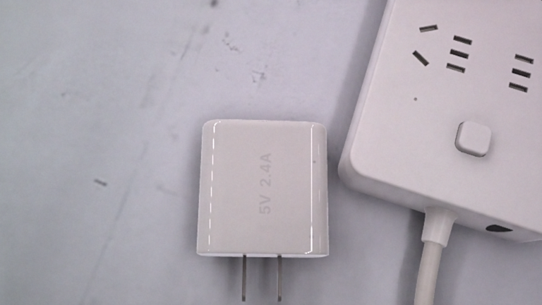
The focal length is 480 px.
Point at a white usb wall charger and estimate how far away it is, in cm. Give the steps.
Position in the image: (246, 162)
Endpoints: (198, 209), (328, 212)
Apparent size = sqrt((328 - 198)**2 + (212 - 209)**2) = 130 px
Actual size ~ 4.7 cm
Distance = focal length * actual size / apparent size = 480 * 4.7 / 130 = 17.4 cm
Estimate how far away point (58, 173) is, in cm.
20.1
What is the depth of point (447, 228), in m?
0.19
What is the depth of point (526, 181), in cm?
18.0
